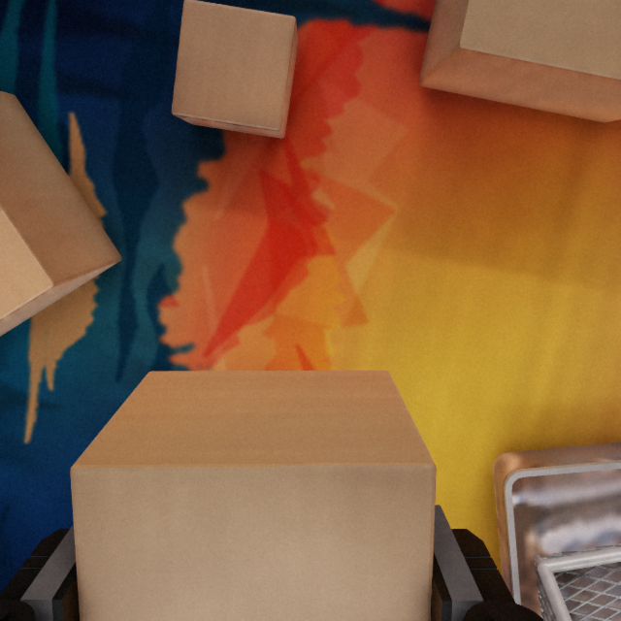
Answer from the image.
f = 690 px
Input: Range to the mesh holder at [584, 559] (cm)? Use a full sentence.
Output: Relative to the camera, the mesh holder at [584, 559] sits at a depth of 20.7 cm.
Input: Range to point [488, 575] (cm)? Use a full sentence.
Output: Relative to the camera, point [488, 575] sits at a depth of 12.3 cm.
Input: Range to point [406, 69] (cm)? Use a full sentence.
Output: Relative to the camera, point [406, 69] sits at a depth of 20.9 cm.
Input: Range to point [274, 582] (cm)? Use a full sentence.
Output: Relative to the camera, point [274, 582] sits at a depth of 11.5 cm.
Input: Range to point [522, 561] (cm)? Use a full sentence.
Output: Relative to the camera, point [522, 561] sits at a depth of 22.2 cm.
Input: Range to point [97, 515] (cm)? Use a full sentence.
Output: Relative to the camera, point [97, 515] sits at a depth of 11.2 cm.
